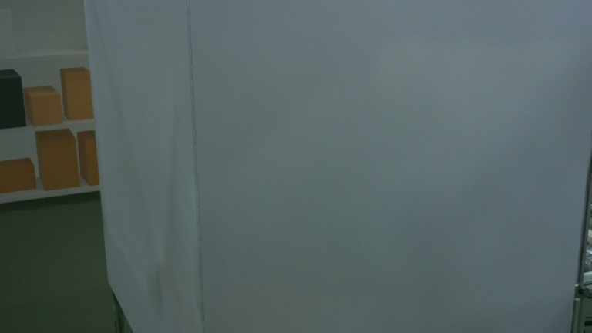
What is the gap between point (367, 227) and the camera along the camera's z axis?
1.745 metres

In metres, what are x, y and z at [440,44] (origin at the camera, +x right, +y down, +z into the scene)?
(0.319, -0.269, 1.694)

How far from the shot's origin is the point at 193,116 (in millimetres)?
1514

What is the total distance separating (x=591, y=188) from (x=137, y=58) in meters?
1.211

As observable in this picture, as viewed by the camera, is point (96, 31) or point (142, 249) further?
point (96, 31)

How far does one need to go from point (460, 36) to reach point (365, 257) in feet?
1.779

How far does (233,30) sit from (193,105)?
0.166 metres

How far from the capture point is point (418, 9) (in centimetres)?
164.9

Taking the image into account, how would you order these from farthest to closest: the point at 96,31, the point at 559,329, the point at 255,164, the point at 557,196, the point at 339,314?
the point at 96,31, the point at 559,329, the point at 557,196, the point at 339,314, the point at 255,164

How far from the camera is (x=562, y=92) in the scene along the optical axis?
1867 millimetres

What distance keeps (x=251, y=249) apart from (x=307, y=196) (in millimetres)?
165

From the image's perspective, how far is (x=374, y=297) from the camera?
1804 millimetres

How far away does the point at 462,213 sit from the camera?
184.3 centimetres

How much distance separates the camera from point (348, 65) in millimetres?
1618

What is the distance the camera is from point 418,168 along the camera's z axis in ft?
5.770

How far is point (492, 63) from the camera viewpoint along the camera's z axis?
5.786 ft

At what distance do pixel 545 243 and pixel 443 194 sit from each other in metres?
0.364

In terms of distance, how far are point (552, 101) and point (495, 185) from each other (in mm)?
246

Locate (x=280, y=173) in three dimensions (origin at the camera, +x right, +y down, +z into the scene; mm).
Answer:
(-33, 15, 1622)

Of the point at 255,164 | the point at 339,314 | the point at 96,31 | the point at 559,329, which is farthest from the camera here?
the point at 96,31

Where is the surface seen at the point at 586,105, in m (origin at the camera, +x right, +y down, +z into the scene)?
(0.723, -0.150, 1.910)

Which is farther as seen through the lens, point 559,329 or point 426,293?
point 559,329
